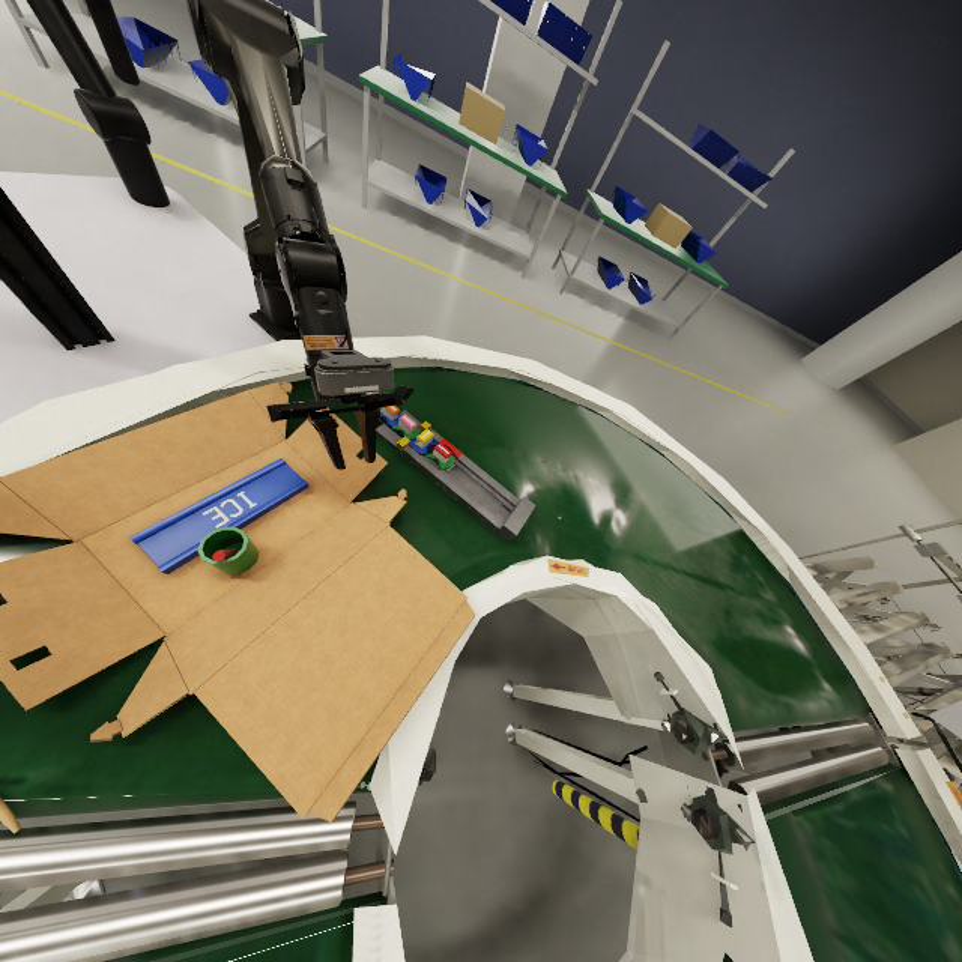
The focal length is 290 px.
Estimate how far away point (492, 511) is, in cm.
56.1
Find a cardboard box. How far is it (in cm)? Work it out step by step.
Location: (326, 656)
Endpoints: (39, 464), (404, 716)
Apparent size = sqrt((404 - 39)**2 + (716 - 464)**2) = 444 px
Actual size ~ 51.3 cm
Distance = focal length * actual size / apparent size = 290 * 51.3 / 444 = 33.5 cm
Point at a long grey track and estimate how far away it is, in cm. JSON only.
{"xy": [501, 507], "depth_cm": 58.5}
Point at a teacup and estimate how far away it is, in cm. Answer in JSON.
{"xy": [247, 546], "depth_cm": 35.9}
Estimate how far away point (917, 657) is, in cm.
101.7
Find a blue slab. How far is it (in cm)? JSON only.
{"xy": [167, 552], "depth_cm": 36.2}
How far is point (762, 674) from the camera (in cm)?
61.7
